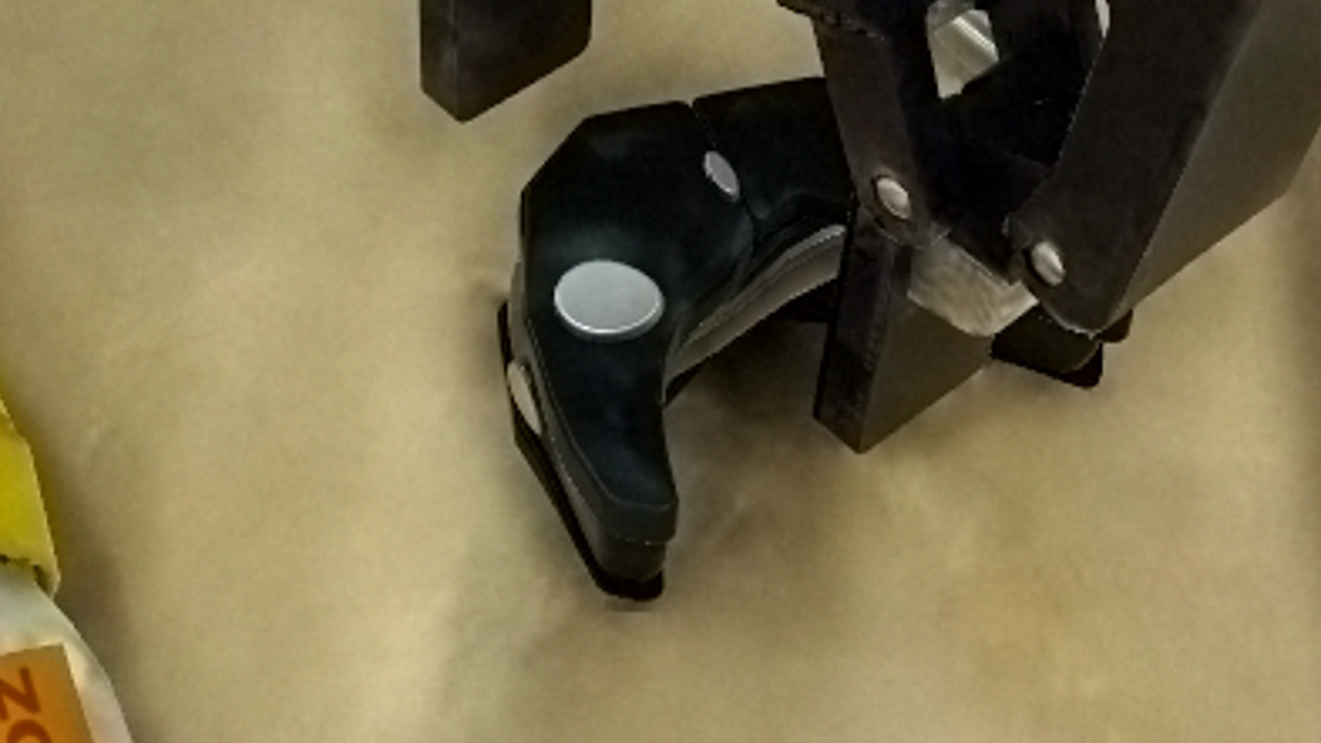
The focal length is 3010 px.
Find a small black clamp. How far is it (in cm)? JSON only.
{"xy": [660, 253], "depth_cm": 33.1}
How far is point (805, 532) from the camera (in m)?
0.333
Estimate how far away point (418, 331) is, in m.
0.351
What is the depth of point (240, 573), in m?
0.324
